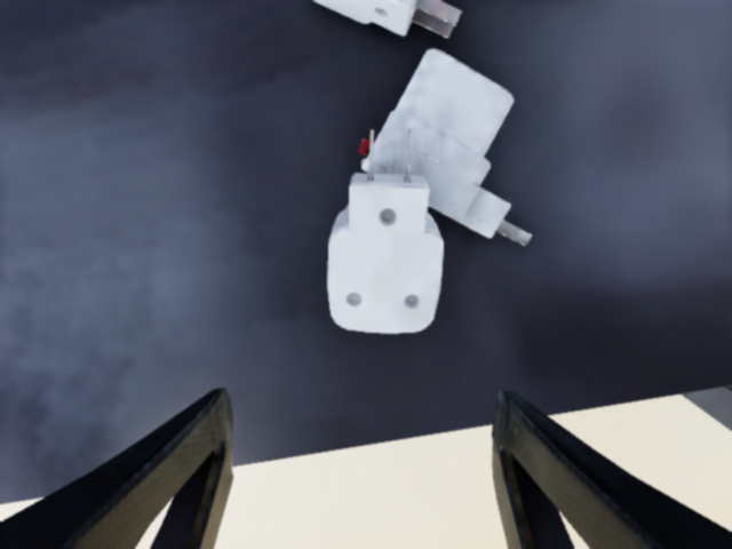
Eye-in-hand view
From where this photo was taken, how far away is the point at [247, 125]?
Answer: 0.176 m
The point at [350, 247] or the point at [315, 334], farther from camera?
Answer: The point at [315, 334]
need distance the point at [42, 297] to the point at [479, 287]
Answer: 0.230 m
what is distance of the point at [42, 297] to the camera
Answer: 0.201 m
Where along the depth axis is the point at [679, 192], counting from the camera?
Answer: 0.180 m
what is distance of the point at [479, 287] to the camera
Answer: 0.194 m
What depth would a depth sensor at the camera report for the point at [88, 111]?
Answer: 0.175 m
